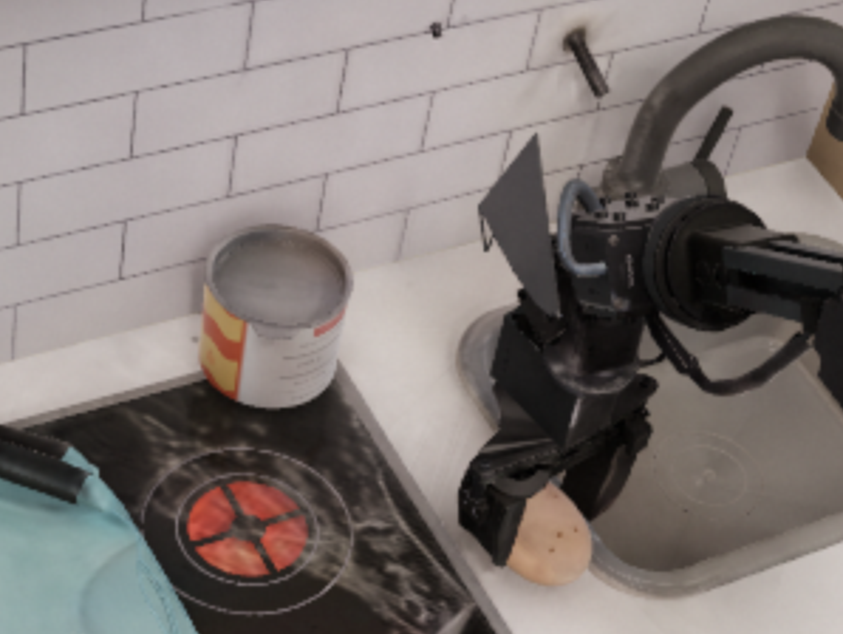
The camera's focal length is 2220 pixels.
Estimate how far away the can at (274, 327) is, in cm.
101.3
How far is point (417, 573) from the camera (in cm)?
96.0
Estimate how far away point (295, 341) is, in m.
0.980
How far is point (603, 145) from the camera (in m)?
1.116
